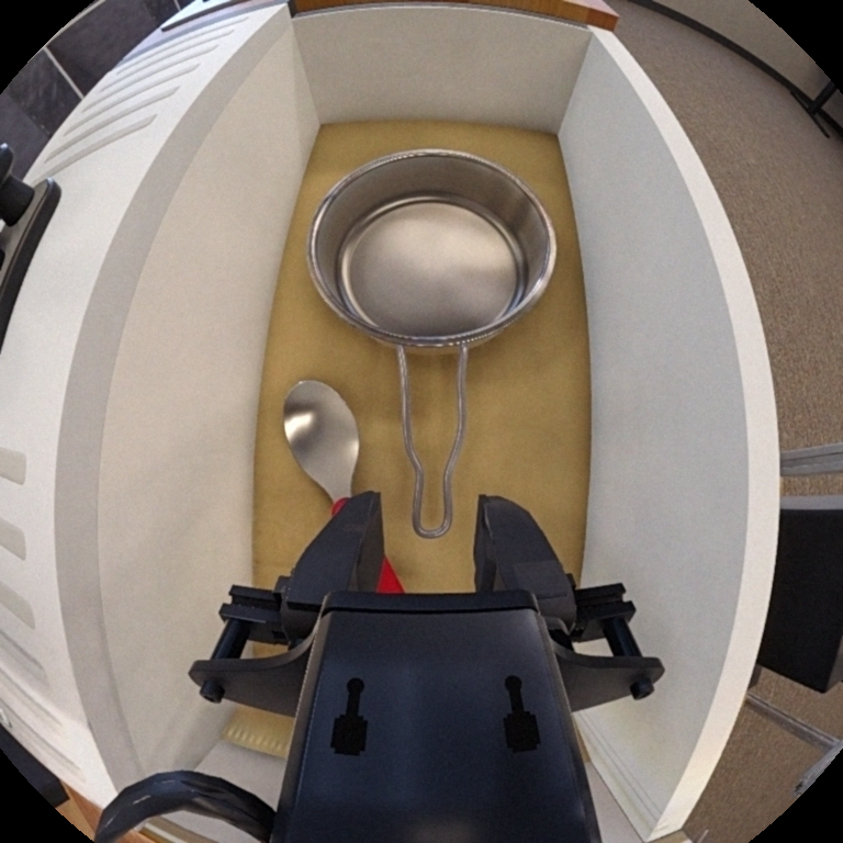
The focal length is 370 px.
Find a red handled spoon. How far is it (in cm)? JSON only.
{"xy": [318, 416], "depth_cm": 14.8}
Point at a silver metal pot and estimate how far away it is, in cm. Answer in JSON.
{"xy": [375, 260], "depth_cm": 15.5}
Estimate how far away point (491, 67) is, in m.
0.127
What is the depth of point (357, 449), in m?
0.147
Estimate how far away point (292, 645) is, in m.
0.064
